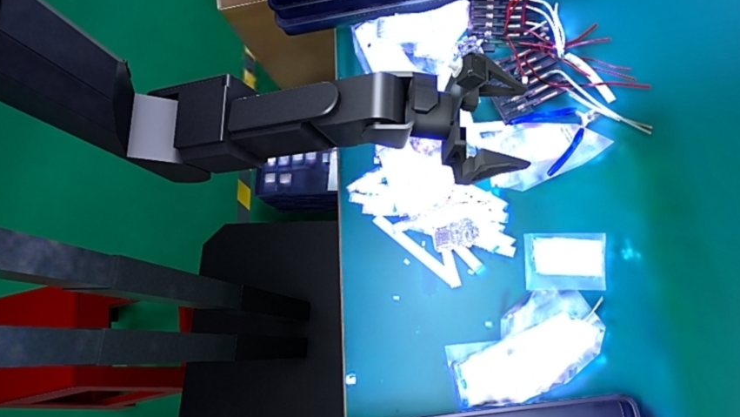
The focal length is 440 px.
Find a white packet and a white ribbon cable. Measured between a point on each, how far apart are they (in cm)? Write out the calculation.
White packet: at (550, 257), depth: about 59.3 cm
White ribbon cable: at (436, 186), depth: about 62.8 cm
Gap in the image plane: about 18.0 cm
Depth gap = 62.8 - 59.3 = 3.5 cm
Distance = sqrt(gap in the image plane^2 + depth gap^2) = sqrt(18.0^2 + 3.5^2) = 18.3 cm
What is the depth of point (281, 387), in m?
1.160
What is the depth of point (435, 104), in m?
0.493
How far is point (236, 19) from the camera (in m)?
1.106
